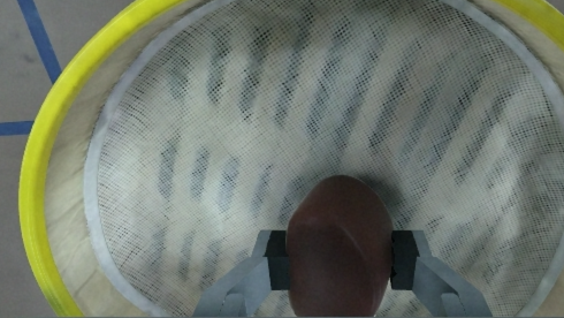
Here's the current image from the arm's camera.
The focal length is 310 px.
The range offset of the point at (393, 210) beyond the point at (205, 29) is 25 mm.
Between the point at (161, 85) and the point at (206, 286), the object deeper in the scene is the point at (206, 286).
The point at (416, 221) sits 142 mm from the camera.
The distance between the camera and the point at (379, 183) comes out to 137 mm.
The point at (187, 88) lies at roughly 133 mm from the camera.
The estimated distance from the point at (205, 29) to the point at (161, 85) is 31 mm.
